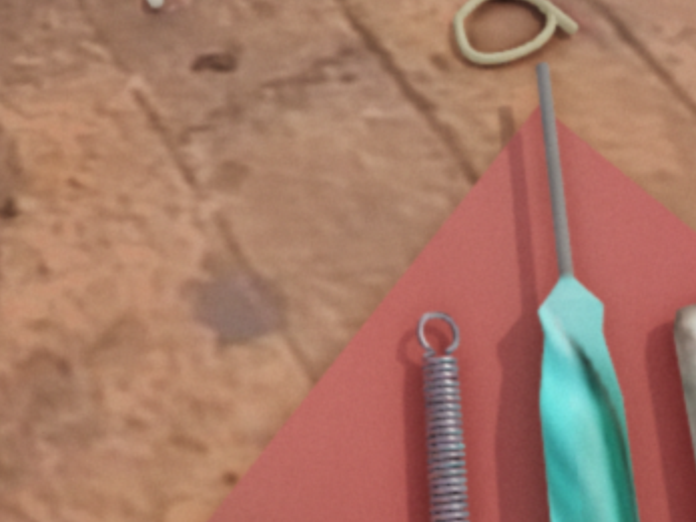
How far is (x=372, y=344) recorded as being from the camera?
10.72 inches

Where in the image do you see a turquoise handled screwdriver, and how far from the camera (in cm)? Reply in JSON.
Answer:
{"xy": [570, 316], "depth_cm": 25.3}

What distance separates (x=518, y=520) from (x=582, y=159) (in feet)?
0.490

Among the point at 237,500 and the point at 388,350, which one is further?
the point at 388,350

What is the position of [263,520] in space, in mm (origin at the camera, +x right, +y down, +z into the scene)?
(-29, 89, 246)

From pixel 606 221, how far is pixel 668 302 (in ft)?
0.130

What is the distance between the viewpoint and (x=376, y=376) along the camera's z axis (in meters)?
0.268

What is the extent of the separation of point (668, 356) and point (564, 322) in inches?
2.02

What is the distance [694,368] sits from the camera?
25.7cm

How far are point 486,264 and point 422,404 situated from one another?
0.204ft

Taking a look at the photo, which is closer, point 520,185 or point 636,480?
point 636,480

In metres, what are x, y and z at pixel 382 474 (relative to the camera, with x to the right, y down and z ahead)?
(0.012, 0.075, 0.254)

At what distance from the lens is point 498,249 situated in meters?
0.289

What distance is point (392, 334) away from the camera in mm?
274

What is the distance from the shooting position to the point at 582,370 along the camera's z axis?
9.56 inches

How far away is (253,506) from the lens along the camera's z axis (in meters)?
0.248

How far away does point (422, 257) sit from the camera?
287mm
